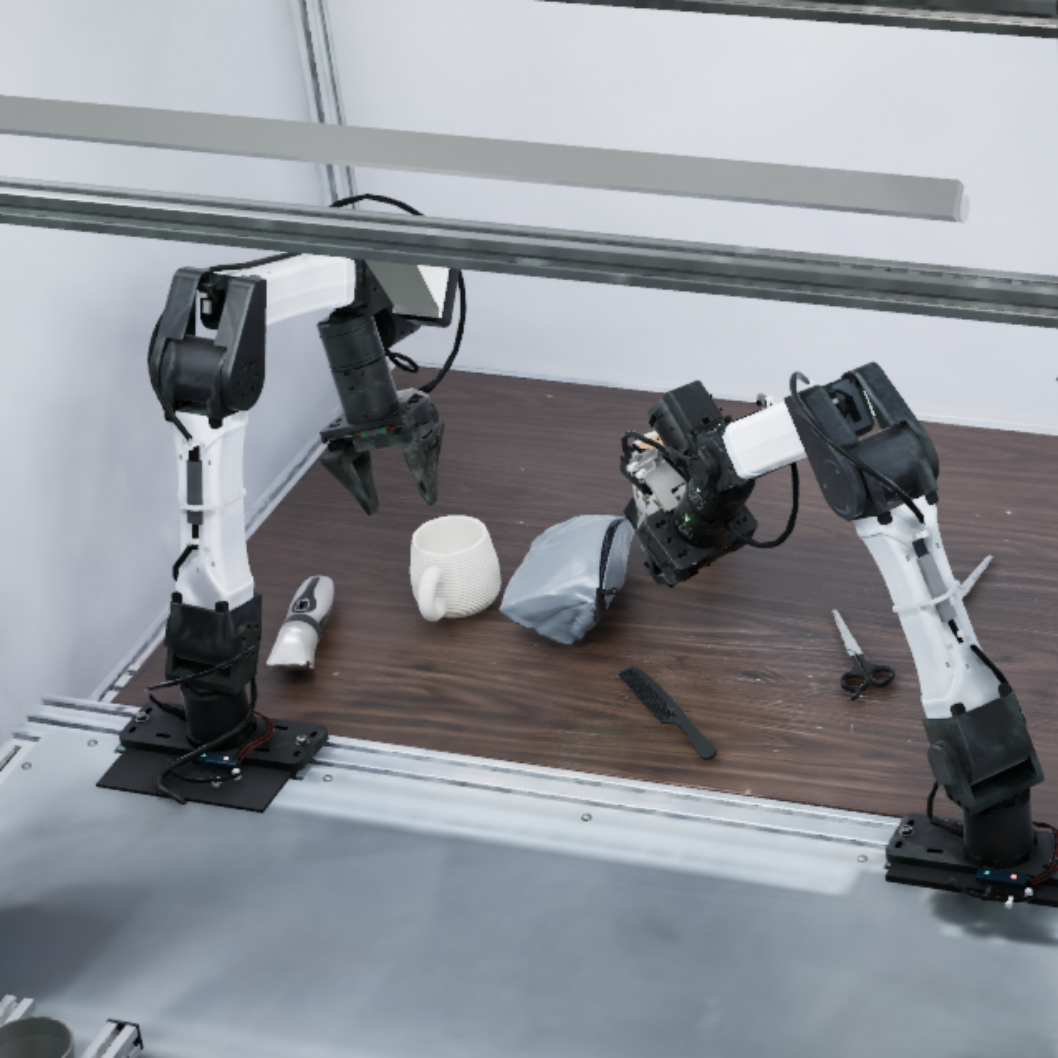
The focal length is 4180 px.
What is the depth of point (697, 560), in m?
4.067
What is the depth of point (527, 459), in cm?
451.0
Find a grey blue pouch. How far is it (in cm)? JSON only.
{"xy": [567, 603], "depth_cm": 415.2}
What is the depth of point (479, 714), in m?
4.101
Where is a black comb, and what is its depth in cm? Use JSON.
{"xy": [653, 694], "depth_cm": 409.1}
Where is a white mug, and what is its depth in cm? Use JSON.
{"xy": [451, 550], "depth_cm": 429.9}
